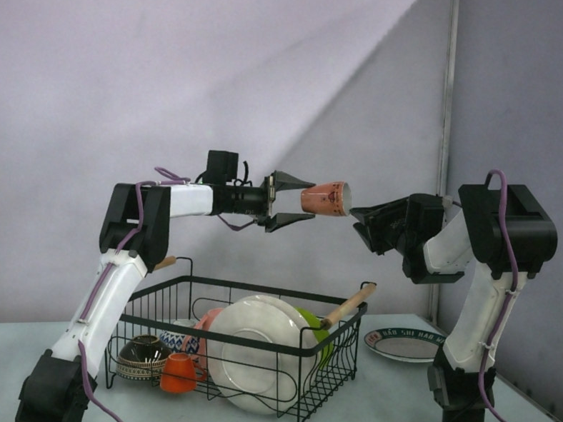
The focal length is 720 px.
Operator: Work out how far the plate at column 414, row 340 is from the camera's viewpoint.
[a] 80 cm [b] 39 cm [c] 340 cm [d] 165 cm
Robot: [d] 165 cm
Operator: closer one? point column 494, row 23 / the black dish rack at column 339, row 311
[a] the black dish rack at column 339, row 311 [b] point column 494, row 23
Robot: [a] the black dish rack at column 339, row 311
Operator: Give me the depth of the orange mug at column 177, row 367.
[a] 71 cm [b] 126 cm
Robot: [b] 126 cm
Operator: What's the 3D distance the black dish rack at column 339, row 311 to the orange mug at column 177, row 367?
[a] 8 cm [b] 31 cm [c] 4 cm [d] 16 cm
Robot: [b] 31 cm
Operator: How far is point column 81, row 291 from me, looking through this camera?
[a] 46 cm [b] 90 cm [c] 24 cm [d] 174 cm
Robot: [d] 174 cm
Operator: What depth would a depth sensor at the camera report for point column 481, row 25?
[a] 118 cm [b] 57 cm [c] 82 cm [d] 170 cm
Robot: [d] 170 cm
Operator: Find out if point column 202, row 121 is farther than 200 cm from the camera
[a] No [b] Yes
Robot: [a] No
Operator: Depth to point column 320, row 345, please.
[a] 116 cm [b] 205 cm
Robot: [a] 116 cm
